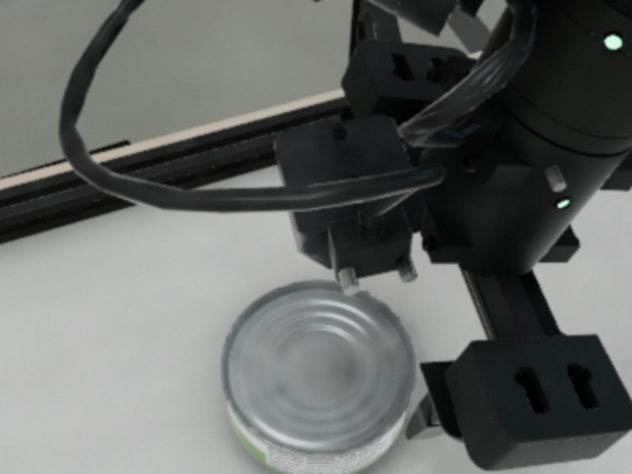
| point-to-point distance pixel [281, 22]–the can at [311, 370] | 147.1 centimeters. |
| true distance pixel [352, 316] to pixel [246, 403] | 6.3 centimeters. |
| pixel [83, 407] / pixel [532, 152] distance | 24.9 centimeters. |
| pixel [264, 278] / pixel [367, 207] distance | 20.7 centimeters. |
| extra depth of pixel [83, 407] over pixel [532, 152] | 14.8 centimeters. |
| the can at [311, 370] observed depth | 38.9 centimeters. |
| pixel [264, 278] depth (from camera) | 45.2 centimeters. |
